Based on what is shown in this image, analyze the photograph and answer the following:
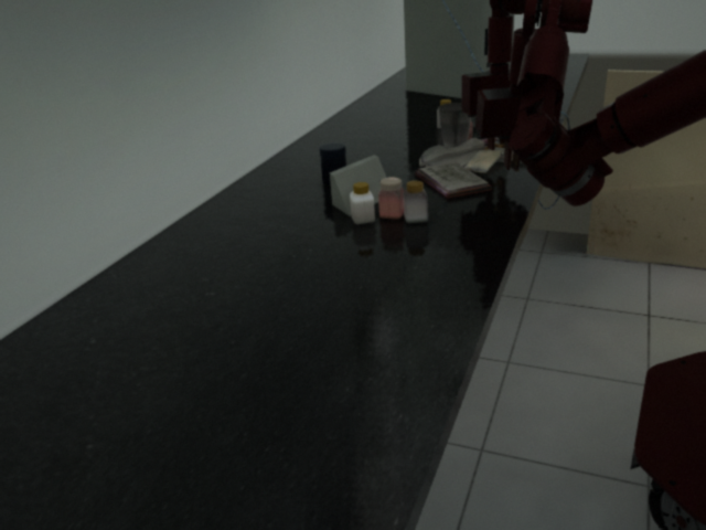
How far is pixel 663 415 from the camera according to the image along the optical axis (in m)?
1.40

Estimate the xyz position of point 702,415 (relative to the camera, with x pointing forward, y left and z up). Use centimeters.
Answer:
(139.2, -74.7, -32.2)

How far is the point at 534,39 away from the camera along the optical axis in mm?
975

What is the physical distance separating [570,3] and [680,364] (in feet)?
3.11

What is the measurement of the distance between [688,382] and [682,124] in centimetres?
90.6

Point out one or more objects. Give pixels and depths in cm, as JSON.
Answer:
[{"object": "pink square bottle", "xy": [389, 203], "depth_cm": 113.8}, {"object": "folded white paper towel", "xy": [481, 163], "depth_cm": 135.0}, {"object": "clear square bottle", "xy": [416, 201], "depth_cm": 111.1}, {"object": "translucent cup", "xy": [458, 135], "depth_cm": 142.9}, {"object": "brown edged flat case", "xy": [442, 176], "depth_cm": 129.2}]

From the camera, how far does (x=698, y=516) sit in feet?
3.82

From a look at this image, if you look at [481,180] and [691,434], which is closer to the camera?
[481,180]

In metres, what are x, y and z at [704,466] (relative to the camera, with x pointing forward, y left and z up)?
(1.267, -0.684, -0.392)

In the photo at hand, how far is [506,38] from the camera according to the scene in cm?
124.2

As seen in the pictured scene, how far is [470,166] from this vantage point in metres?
1.36

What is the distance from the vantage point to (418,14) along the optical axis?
188.8 cm

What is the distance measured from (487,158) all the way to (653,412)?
0.66 meters

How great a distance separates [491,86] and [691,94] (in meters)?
0.55

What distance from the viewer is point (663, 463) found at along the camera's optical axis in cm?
128.1

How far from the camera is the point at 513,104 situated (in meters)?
1.14

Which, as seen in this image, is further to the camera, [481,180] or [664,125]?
[481,180]

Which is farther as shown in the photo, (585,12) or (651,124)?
(585,12)
